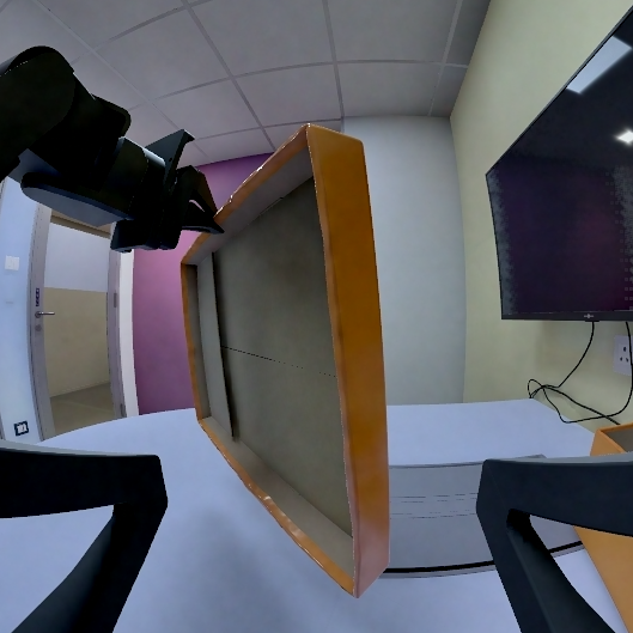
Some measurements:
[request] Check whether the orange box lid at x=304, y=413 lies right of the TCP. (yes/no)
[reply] no
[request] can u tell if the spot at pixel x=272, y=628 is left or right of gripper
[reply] left
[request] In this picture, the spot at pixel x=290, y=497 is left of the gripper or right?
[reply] left
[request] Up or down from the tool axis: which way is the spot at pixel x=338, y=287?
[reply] up
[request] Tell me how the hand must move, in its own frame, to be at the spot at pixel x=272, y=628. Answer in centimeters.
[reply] left by 5.7 cm, down by 26.3 cm, forward by 13.7 cm
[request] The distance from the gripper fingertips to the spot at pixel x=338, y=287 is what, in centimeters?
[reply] 8.1 cm
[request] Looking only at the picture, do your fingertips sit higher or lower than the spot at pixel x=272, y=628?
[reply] higher
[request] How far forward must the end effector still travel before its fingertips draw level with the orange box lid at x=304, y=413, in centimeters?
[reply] 16.0 cm
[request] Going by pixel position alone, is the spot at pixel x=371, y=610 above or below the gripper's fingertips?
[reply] below
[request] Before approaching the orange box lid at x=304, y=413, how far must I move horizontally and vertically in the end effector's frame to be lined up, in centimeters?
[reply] left by 1.8 cm, down by 3.1 cm
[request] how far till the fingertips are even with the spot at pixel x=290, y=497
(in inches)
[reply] 7.4 in
